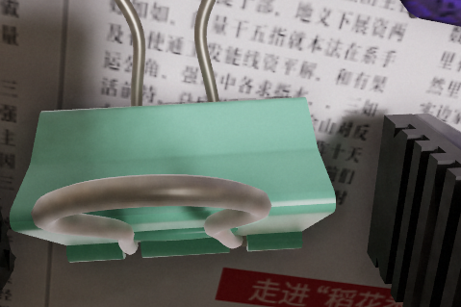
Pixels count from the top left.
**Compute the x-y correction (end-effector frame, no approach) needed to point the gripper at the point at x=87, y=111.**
Left 0.6 inches and up 0.5 inches.

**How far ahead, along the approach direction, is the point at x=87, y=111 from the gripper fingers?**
0.2 inches.

